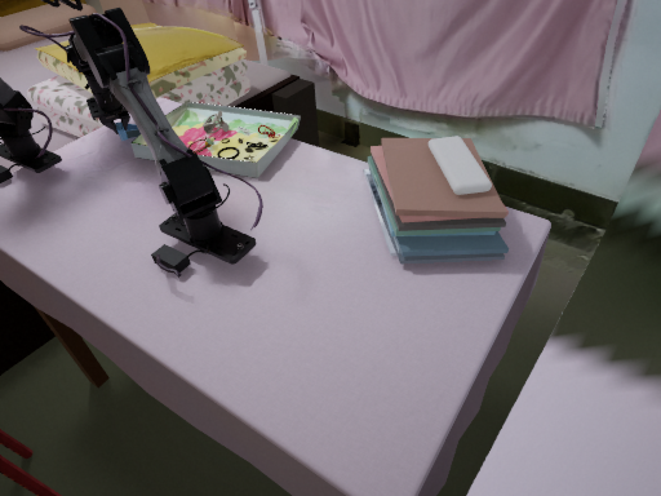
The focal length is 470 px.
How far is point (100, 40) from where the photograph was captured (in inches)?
32.68

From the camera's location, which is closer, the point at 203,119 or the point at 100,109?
the point at 100,109

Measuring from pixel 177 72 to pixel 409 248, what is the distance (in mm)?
1291

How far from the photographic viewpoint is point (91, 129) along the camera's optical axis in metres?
1.764

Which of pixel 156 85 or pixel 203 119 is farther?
pixel 156 85

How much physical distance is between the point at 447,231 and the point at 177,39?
1.464 metres

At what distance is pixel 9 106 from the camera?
106.9 centimetres

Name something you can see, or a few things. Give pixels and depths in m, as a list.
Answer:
- flat brown slab (429, 189): 0.860 m
- white case (456, 165): 0.874 m

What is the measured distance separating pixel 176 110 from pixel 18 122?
380 millimetres

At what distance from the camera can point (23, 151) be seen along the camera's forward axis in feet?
3.711

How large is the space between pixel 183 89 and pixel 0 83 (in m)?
0.793

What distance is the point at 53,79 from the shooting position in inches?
75.38

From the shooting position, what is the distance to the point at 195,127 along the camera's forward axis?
1.300 m

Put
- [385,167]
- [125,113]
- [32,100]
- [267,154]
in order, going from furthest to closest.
[32,100] → [125,113] → [267,154] → [385,167]

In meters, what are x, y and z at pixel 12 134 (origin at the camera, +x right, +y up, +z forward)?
(-0.753, 0.267, 1.105)

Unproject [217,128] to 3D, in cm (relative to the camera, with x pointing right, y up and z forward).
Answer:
(-31.2, 33.0, 128.8)

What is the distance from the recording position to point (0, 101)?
105.0 cm

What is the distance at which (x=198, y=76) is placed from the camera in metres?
1.787
